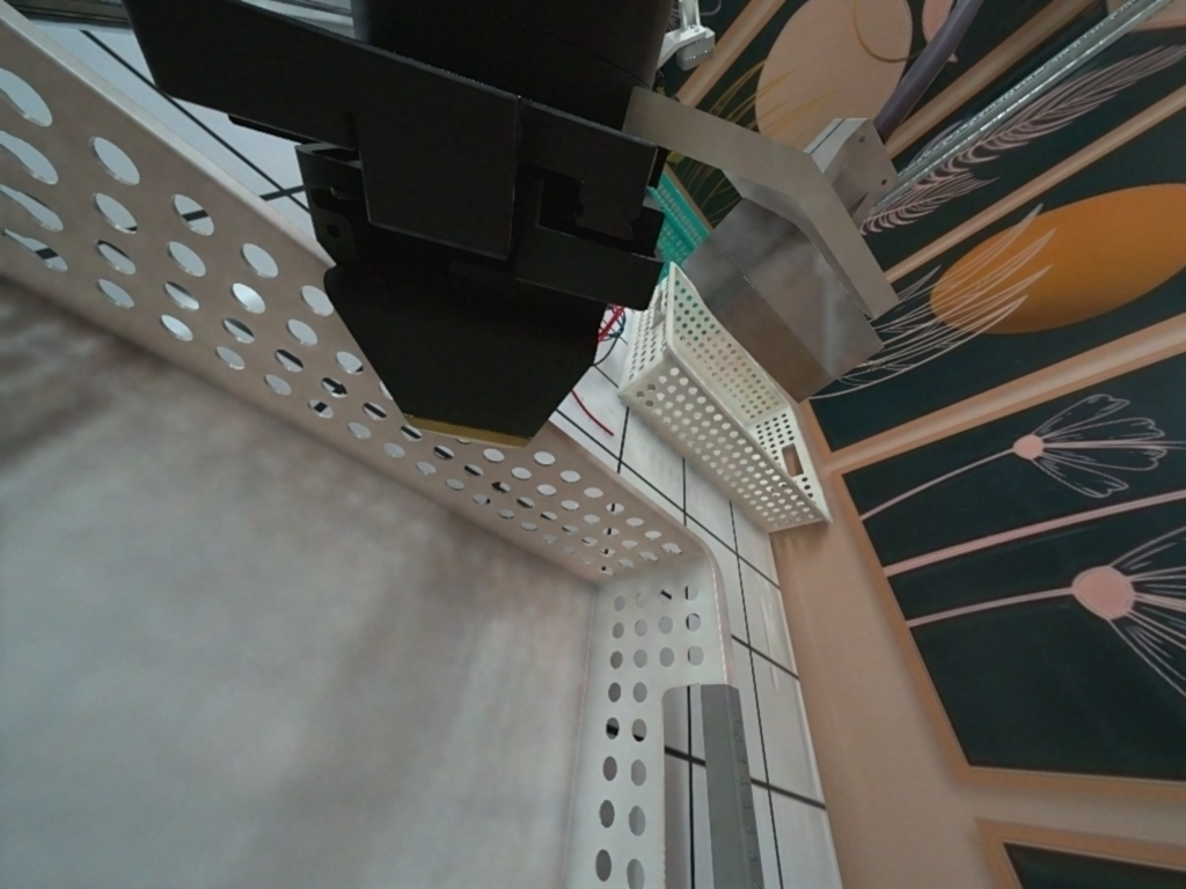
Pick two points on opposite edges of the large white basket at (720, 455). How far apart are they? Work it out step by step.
Real size ≈ 36.6 cm
Edges: (634, 314), (803, 524)
Apparent size = √((803 - 634)² + (524 - 314)²) = 270 px
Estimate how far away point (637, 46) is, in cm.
6.1
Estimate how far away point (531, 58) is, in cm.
5.4
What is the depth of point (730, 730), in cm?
14.3
